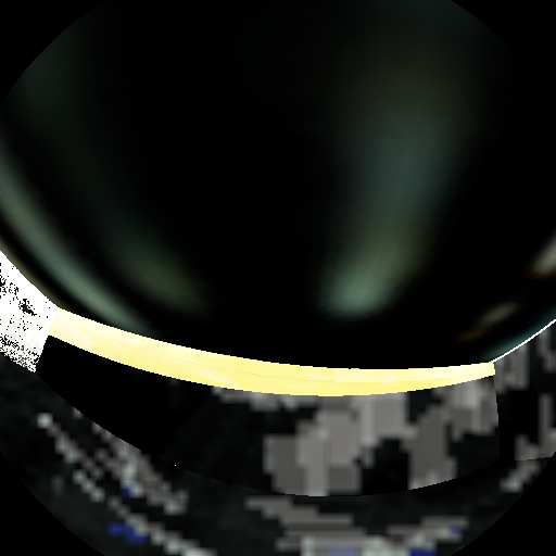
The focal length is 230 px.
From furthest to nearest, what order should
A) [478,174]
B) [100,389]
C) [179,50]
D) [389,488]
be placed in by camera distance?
[100,389]
[389,488]
[478,174]
[179,50]

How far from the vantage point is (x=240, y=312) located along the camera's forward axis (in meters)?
0.521

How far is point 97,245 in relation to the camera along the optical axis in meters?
0.392

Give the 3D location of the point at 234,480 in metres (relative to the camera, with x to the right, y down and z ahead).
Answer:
(-0.161, 0.741, 0.579)

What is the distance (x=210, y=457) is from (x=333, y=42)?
1.064m

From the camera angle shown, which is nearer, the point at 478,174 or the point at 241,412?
the point at 478,174

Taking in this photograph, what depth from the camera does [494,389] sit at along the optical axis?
62.8 centimetres

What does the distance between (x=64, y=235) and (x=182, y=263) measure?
362 mm

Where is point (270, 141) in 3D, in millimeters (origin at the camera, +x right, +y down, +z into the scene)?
(-7, -140, 203)

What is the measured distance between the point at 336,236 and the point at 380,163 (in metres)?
0.118

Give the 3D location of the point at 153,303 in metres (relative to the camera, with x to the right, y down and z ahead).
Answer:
(-0.356, 0.073, 0.576)

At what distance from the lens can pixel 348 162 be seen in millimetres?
208

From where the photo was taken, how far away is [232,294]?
0.461 m

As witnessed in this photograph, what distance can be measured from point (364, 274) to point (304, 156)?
8.42 inches

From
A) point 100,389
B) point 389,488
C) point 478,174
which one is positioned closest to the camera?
point 478,174

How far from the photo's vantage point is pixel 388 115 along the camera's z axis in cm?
15.7

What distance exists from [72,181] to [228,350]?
2.383ft

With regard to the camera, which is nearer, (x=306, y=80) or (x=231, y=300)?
(x=306, y=80)

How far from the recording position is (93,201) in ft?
0.941

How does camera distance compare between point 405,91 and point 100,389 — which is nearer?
point 405,91

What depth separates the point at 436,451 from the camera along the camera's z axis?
0.549m

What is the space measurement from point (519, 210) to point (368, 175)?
24.8 centimetres

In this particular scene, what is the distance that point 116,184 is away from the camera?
0.847 feet
